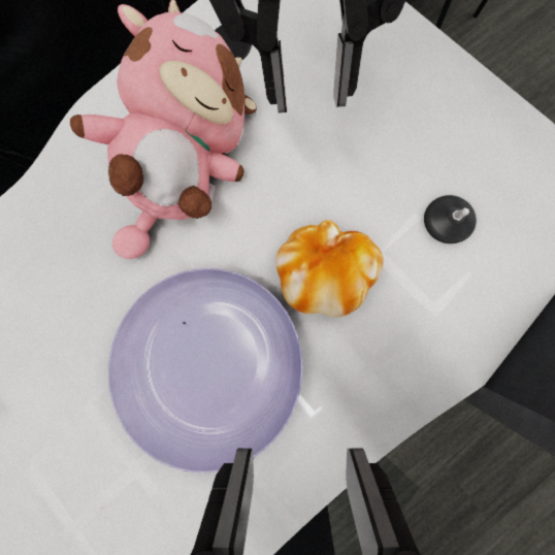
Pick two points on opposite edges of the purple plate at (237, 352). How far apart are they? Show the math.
True size ≈ 19.9 cm
Opposite edges: (112, 404), (297, 334)
Size in pixels = √((297 − 112)² + (404 − 334)²) = 198 px
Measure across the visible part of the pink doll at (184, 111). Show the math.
True size ≈ 15.1 cm
Opposite edges: (96, 142), (244, 90)
Size in pixels = √((244 − 96)² + (142 − 90)²) = 157 px
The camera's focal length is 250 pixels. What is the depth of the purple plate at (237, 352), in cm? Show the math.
Depth = focal length × true size ÷ size in pixels = 250 × 19.9 ÷ 198 = 25.1 cm
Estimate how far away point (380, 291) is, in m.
0.278
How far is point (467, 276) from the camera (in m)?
0.276
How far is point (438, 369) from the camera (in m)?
0.266
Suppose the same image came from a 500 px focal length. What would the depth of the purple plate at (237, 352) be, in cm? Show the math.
Depth = focal length × true size ÷ size in pixels = 500 × 19.9 ÷ 198 = 50.3 cm
